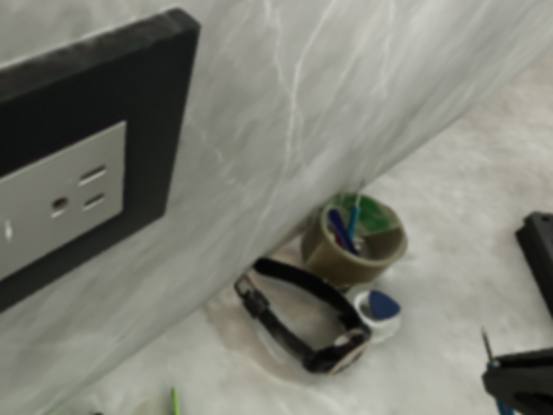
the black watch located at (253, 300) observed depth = 373 millimetres
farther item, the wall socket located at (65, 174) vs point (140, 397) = Point (140, 397)
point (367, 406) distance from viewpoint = 373 millimetres
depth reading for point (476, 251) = 534 millimetres
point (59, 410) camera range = 284 millimetres
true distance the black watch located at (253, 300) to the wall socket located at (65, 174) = 277 millimetres
